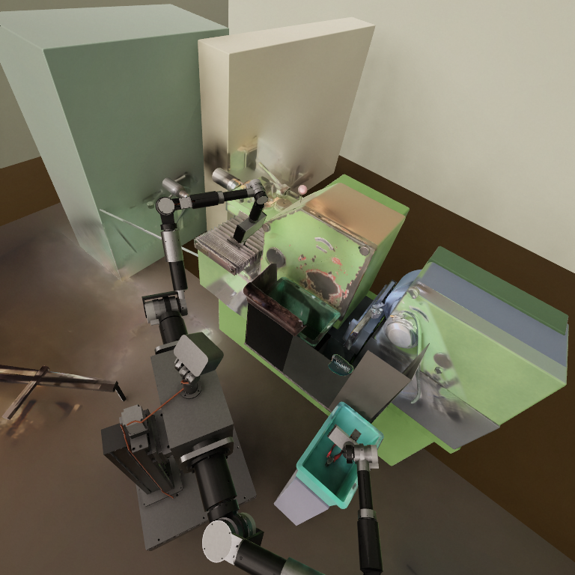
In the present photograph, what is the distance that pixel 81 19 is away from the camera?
194.0 centimetres

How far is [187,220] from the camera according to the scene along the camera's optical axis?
308.7 centimetres

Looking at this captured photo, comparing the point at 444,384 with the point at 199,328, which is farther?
the point at 199,328

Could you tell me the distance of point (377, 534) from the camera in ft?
2.629

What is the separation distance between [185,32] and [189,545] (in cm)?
304.5

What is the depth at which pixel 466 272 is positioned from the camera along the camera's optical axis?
4.691 ft

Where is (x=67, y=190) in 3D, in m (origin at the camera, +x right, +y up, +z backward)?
(-1.624, 0.714, -2.418)

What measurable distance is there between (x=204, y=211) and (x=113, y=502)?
2.391m

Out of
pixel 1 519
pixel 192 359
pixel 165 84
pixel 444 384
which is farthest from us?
pixel 165 84

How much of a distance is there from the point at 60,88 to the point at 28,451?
6.767ft

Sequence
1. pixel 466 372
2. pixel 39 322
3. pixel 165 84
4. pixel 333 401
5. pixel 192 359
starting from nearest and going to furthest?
pixel 192 359
pixel 466 372
pixel 333 401
pixel 165 84
pixel 39 322

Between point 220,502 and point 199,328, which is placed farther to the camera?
point 199,328

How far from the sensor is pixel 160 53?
6.653ft

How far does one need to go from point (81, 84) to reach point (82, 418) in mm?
1984

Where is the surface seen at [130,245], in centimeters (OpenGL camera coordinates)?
(-128.8, 34.1, -269.5)

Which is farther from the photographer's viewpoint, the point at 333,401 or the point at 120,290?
the point at 120,290

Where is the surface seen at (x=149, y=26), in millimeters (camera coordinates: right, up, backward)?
(-862, 1628, -2048)

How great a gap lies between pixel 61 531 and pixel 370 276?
2.111 meters

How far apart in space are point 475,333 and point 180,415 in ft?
3.475

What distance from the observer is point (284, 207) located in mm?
1811

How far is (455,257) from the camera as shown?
4.875 feet

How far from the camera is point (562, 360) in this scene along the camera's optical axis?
1190mm

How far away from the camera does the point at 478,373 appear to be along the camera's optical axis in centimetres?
129.2
